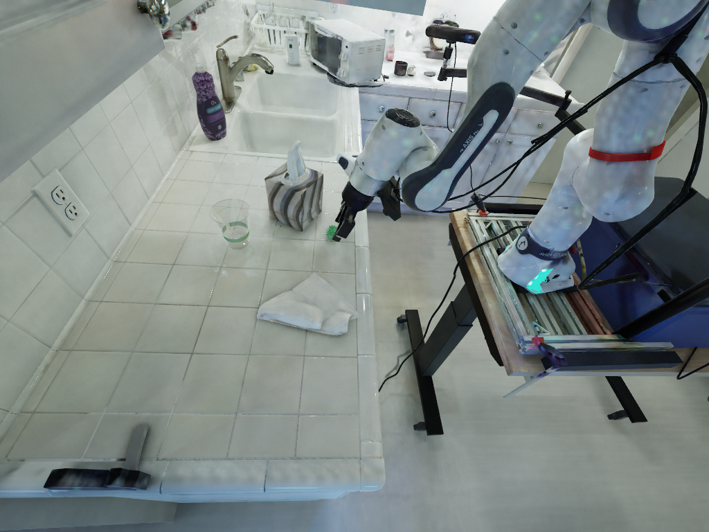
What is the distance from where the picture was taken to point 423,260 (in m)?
2.081

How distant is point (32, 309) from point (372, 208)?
2005mm

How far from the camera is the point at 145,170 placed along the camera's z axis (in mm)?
834

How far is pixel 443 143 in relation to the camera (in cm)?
190.0

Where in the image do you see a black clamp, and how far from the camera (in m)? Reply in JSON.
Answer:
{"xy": [114, 482], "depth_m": 0.400}

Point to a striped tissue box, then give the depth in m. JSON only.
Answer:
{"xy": [290, 201], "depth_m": 0.787}

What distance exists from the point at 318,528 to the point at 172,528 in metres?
0.533

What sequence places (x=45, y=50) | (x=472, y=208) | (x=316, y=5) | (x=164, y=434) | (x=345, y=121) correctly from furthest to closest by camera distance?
(x=472, y=208) → (x=316, y=5) → (x=345, y=121) → (x=164, y=434) → (x=45, y=50)

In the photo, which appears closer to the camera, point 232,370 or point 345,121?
point 232,370

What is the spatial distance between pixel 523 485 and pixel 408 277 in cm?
116.4

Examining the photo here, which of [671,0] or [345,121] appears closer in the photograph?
[671,0]

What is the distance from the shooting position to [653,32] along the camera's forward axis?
39.4 centimetres

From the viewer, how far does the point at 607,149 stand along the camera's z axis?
0.562 meters

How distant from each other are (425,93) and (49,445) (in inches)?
75.49

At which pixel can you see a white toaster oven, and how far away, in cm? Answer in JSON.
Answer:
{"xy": [363, 63], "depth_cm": 148.7}

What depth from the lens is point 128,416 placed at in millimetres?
524

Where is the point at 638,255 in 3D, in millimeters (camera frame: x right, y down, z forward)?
(732, -28, 778)

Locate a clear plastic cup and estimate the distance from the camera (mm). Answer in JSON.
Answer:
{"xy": [236, 232], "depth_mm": 729}

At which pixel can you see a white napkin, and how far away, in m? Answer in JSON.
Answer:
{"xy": [295, 305], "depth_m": 0.669}

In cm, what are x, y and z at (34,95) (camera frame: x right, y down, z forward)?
(-21.3, -11.3, 20.0)

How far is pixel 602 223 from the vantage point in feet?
2.843

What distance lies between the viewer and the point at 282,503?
1.179 meters
